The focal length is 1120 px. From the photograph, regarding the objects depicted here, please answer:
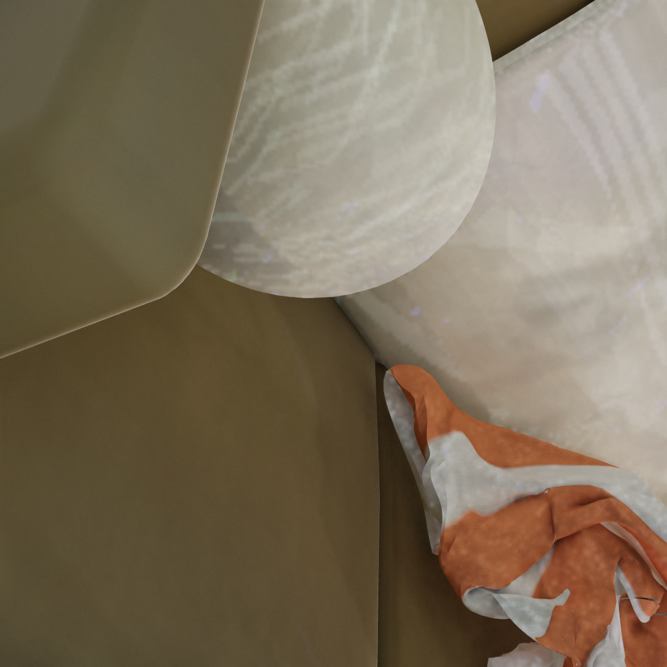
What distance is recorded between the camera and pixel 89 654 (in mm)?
671

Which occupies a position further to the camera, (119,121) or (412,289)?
(412,289)

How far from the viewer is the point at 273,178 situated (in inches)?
25.62

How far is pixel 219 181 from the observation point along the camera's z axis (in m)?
0.43

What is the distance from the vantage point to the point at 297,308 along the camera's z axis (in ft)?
3.55

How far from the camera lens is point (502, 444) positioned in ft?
3.94

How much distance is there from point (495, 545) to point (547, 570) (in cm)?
7.6

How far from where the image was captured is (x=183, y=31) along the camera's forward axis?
435mm

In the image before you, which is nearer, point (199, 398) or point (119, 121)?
point (119, 121)

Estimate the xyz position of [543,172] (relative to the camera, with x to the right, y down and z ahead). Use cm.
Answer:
(19.6, -15.0, 104.7)

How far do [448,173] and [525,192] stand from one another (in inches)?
14.63

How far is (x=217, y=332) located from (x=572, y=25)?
40.6cm

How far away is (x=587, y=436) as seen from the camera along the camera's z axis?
4.239 feet

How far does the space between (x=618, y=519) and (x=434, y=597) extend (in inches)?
7.76

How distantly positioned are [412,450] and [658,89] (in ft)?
1.39

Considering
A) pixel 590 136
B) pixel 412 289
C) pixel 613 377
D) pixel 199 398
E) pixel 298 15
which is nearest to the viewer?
pixel 298 15

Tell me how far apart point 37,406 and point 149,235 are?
34.3 cm

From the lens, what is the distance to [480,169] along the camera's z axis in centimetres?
74.6

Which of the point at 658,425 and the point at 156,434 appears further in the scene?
the point at 658,425

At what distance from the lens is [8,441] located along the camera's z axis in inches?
26.13

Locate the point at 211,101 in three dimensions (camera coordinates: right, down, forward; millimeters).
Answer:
(-48, -90, 438)

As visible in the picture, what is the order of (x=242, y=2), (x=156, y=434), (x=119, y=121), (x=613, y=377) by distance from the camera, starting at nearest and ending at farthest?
(x=119, y=121) < (x=242, y=2) < (x=156, y=434) < (x=613, y=377)

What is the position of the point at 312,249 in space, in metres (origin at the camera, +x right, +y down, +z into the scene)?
(-0.013, -0.051, 0.689)
